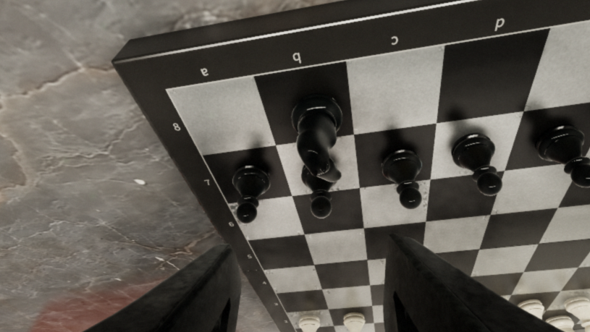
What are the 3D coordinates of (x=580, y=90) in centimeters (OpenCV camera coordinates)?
(10.2, -2.7, 11.7)

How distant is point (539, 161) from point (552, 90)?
3.7cm

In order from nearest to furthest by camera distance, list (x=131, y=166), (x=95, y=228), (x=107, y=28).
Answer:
1. (x=107, y=28)
2. (x=131, y=166)
3. (x=95, y=228)

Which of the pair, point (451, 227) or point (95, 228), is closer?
point (451, 227)

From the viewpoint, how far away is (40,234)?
219 millimetres

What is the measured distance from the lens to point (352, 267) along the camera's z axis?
206 mm

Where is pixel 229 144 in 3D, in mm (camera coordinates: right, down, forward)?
(-26, -9, 139)

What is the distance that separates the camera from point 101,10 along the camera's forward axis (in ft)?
0.397

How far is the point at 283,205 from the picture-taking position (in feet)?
0.543

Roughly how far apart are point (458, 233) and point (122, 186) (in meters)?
0.181

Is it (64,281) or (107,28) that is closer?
(107,28)

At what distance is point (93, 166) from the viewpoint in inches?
6.89

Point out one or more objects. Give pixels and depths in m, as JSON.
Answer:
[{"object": "black chess pawn", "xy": [567, 142], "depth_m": 0.123}, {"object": "black chess knight", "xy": [321, 124], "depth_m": 0.111}, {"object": "white chess pawn", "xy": [577, 306], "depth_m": 0.225}]

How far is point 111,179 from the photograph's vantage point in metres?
0.181

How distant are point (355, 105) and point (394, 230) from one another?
0.274 feet

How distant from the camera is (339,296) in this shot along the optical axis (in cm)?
23.3

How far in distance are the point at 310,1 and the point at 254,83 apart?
0.034 meters

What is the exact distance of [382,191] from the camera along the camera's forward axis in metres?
0.156
